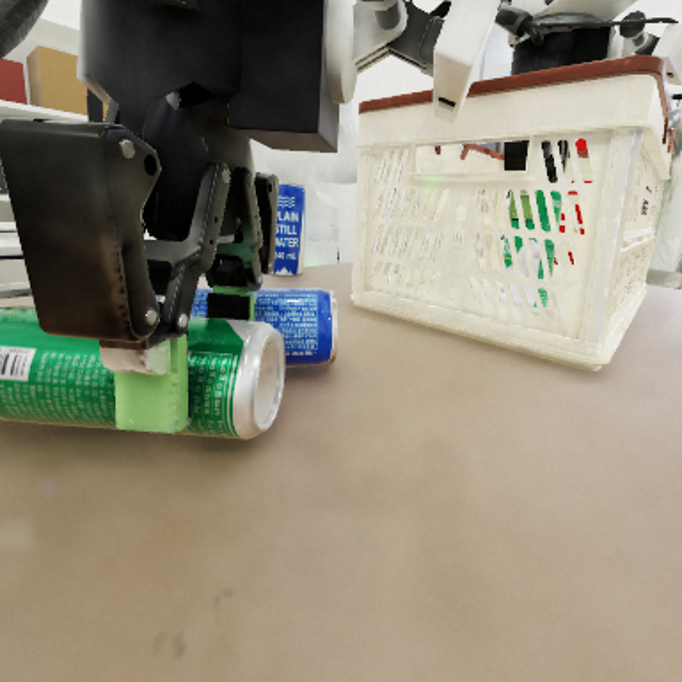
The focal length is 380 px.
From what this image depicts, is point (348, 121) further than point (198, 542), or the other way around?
point (348, 121)

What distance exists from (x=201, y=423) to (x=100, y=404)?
1.63 inches

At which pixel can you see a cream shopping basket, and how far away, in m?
[452, 182], 0.296 m

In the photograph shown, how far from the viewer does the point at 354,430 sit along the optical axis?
198 millimetres

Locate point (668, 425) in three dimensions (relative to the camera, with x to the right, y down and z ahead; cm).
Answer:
(18.5, 4.2, 20.0)

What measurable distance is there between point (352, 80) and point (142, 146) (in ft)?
0.27

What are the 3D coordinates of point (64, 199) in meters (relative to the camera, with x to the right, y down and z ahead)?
(-0.066, -0.038, 0.096)

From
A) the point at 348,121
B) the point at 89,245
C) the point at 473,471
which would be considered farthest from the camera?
the point at 348,121

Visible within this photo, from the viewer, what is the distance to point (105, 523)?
150 millimetres

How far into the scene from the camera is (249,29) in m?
0.11

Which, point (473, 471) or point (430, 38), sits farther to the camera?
point (473, 471)

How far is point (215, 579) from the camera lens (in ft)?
0.43

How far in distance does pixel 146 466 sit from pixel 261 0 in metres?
0.18

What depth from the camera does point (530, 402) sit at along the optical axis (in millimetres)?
223

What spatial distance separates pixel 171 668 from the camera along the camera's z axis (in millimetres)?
110

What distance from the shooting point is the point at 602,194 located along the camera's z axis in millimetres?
220

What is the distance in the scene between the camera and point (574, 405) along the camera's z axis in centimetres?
21.9

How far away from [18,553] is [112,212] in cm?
11.0
